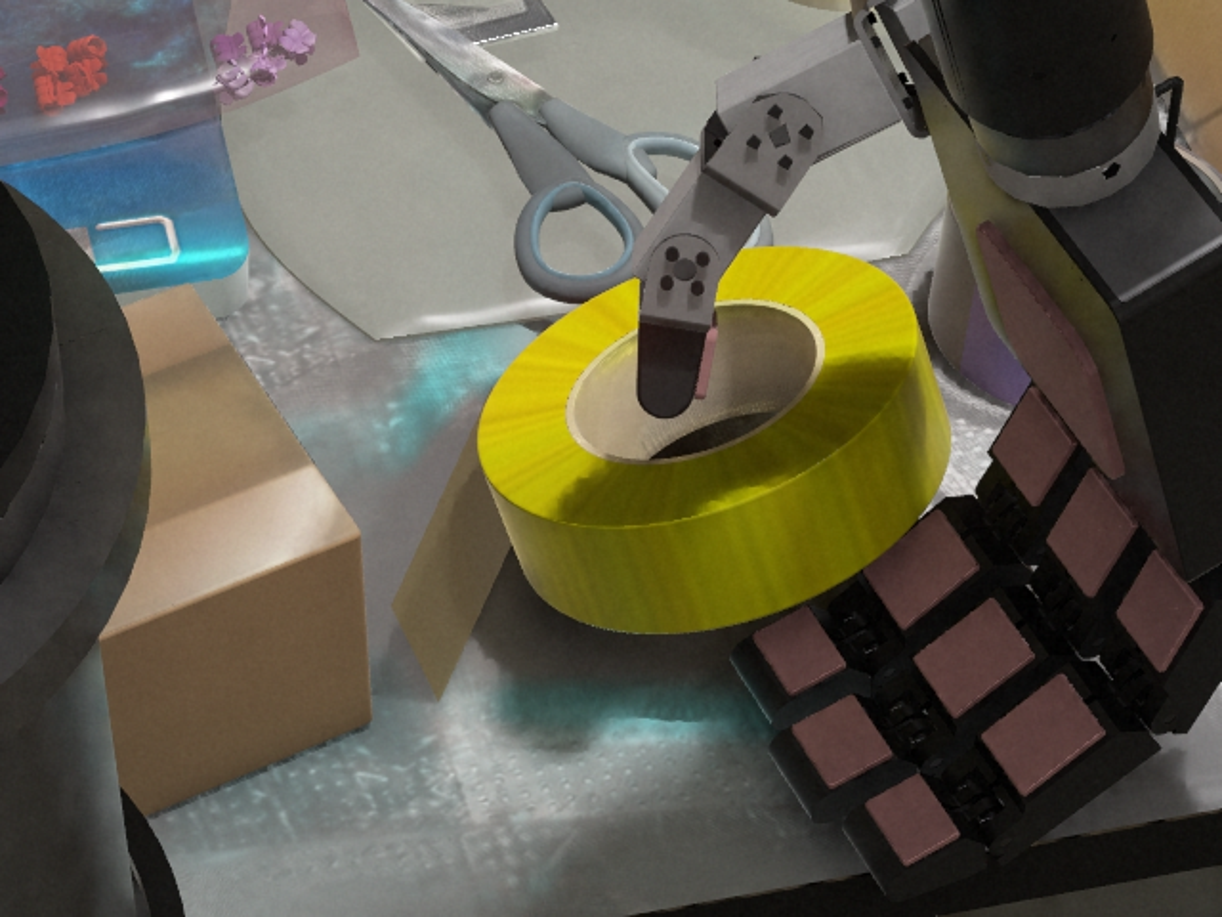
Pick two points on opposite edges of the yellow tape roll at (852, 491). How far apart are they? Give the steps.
Actual span ≈ 15.6 cm
Opposite edges: (429, 519), (937, 383)
Apparent span = √((937 - 429)² + (519 - 383)²) = 526 px
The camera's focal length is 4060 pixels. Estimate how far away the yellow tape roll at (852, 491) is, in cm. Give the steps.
Distance from the camera = focal length · actual span / apparent span = 4060 · 15.6 / 526 = 120.4 cm
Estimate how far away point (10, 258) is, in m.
0.715
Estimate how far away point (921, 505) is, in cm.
118.1
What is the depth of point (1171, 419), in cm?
101.2
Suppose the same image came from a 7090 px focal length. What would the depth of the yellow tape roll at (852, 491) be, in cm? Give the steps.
Distance from the camera = focal length · actual span / apparent span = 7090 · 15.6 / 526 = 210.3 cm
